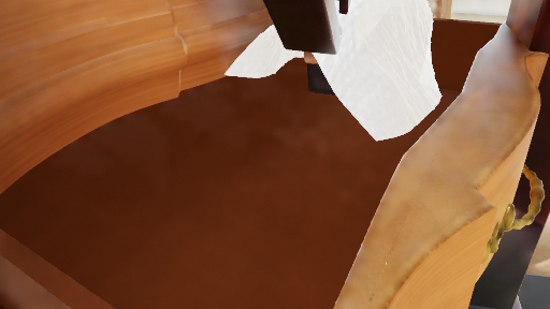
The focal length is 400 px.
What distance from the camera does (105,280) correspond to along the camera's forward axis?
0.239 meters

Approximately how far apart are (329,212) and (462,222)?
0.134m

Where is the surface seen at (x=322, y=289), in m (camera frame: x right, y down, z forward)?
(0.026, 0.075, 0.224)

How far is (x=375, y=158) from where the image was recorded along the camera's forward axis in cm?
32.8

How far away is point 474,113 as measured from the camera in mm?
215

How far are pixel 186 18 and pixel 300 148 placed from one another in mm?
154

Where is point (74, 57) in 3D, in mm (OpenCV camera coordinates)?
(-97, -47, 195)

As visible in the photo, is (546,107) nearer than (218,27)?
No

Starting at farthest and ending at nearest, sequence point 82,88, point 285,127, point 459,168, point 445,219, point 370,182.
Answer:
1. point 285,127
2. point 370,182
3. point 82,88
4. point 459,168
5. point 445,219

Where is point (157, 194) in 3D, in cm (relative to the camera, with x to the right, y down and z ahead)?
(-8.9, 3.1, 30.7)

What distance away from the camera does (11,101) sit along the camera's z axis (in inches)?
6.65

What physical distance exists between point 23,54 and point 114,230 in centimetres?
14.0

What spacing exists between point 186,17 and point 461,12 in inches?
76.36

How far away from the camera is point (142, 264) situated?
9.76 inches

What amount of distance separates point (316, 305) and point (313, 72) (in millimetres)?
130

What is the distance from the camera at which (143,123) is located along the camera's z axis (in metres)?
0.408

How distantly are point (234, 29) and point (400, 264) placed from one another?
0.179 metres

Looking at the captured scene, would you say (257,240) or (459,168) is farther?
(257,240)

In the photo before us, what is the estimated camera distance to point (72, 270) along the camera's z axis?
0.247 metres

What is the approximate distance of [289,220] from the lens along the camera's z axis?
0.894 ft

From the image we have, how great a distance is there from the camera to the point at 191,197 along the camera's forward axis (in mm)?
300

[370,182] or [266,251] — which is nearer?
[266,251]

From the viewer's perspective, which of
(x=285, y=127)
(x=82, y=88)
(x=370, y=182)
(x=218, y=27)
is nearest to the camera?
(x=82, y=88)
